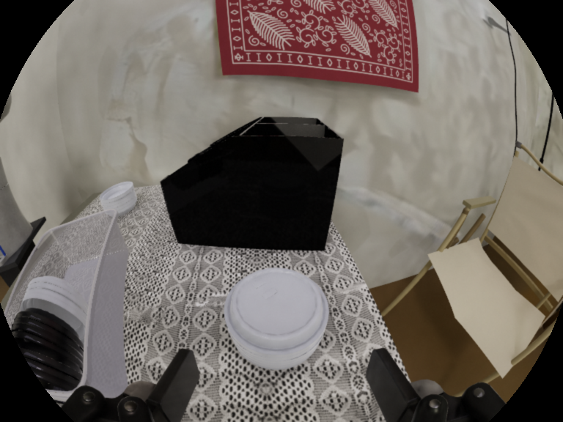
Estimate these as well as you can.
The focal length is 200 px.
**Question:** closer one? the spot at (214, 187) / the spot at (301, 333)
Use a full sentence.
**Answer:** Of the spot at (214, 187) and the spot at (301, 333), nearest the camera position is the spot at (301, 333).

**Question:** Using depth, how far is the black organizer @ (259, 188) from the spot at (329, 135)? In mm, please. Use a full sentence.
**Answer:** The actual distance between the black organizer @ (259, 188) and the spot at (329, 135) is close to 114mm.

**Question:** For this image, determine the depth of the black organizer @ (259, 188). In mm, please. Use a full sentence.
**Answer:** From the lens, the black organizer @ (259, 188) is about 217mm away.

